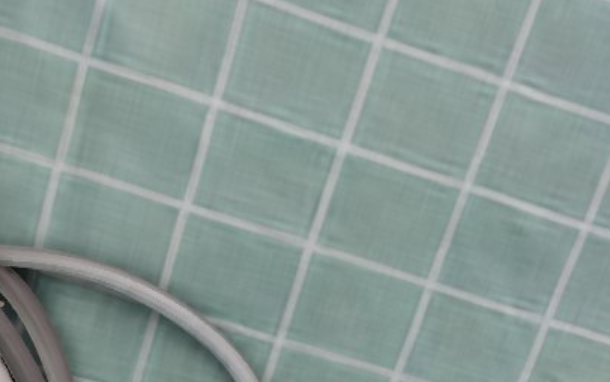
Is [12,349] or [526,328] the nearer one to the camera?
[12,349]

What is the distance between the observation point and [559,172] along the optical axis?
0.479 ft

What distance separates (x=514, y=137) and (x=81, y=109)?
156 millimetres

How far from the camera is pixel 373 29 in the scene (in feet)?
0.45

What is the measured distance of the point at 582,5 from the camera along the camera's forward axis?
142 mm

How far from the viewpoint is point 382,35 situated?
0.454ft

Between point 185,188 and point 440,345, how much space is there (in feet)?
0.38

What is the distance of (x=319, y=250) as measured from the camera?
0.468 feet

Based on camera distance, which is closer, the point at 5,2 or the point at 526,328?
the point at 5,2

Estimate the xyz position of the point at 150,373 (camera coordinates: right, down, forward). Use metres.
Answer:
(-0.060, 0.071, 0.142)

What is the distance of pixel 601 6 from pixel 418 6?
6.4cm

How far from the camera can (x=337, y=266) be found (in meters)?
0.14

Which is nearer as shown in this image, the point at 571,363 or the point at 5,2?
the point at 5,2

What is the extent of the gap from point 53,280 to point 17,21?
0.09 m

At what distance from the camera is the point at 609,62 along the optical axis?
14.4cm

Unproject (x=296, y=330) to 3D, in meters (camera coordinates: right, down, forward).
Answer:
(-0.004, 0.054, 0.144)

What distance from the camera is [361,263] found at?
5.67 inches
